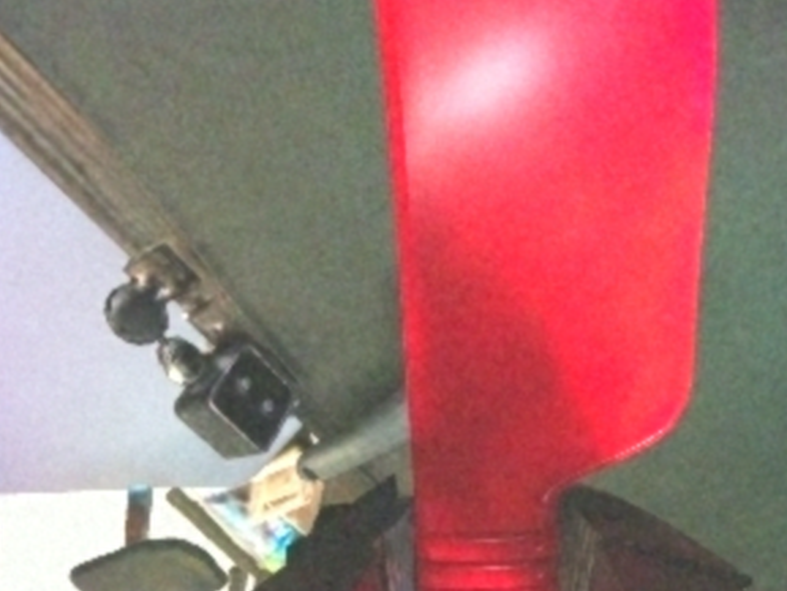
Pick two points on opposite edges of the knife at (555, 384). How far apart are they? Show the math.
Real size ≈ 3.9 cm
Edge pixels: (406, 384), (691, 384)
Apparent size = 691 - 406 = 285 px
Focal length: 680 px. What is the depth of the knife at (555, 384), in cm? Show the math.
Depth = focal length * real size / apparent size = 680 * 3.9 / 285 = 9.3 cm
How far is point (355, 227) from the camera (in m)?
0.317
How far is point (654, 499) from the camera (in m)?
0.460
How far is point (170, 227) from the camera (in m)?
0.317
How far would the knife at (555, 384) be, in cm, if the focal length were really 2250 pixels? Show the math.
Depth = focal length * real size / apparent size = 2250 * 3.9 / 285 = 30.8 cm
